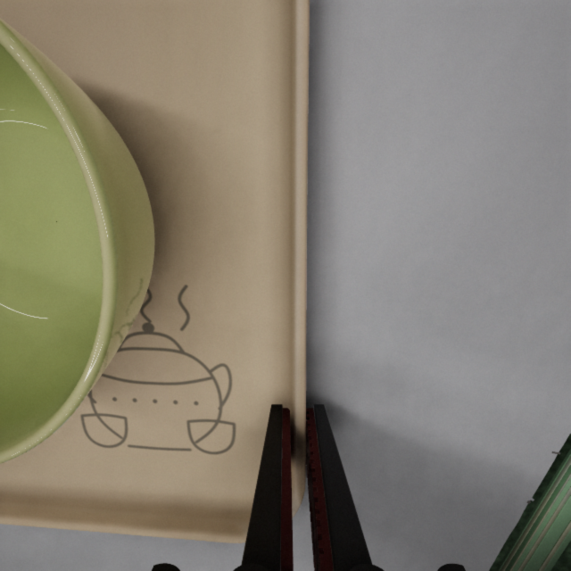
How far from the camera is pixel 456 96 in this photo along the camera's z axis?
0.445 ft

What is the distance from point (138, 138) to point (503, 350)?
0.161 metres

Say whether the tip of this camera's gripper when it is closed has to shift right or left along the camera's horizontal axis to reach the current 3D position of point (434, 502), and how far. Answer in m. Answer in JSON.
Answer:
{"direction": "right", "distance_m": 0.062}

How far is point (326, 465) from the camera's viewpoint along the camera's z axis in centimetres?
12.6

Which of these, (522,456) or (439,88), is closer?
(439,88)

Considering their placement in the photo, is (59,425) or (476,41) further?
(476,41)

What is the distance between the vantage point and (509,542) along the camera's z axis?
0.899 meters

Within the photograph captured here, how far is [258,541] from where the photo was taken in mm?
99

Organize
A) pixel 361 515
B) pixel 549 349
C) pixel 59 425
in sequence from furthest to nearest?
1. pixel 361 515
2. pixel 549 349
3. pixel 59 425

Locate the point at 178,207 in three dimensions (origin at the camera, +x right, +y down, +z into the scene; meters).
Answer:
(-0.040, -0.029, 0.146)

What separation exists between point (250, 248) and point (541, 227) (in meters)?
0.107

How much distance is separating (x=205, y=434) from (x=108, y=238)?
0.113 meters

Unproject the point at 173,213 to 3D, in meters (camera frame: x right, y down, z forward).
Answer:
(-0.042, -0.027, 0.147)

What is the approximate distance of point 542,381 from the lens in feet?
0.519

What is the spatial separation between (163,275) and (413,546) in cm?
16.8

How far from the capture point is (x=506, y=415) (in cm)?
16.3

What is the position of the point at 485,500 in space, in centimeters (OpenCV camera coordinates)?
(8.9, 9.6, 17.4)

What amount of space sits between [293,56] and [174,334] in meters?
0.109

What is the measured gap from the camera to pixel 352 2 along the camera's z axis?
13.1 cm

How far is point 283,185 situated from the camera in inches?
5.51

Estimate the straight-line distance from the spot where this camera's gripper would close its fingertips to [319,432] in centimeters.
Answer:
2.1

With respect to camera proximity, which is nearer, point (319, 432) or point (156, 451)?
point (319, 432)

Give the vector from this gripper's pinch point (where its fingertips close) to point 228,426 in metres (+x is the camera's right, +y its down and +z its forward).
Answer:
(-0.029, 0.000, 0.006)

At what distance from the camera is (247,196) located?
14.3 centimetres

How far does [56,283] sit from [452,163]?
15.3 cm

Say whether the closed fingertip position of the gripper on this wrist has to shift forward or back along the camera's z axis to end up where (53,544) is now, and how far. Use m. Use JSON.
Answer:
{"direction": "forward", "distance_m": 0.043}

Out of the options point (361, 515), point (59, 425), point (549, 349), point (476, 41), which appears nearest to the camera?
point (59, 425)
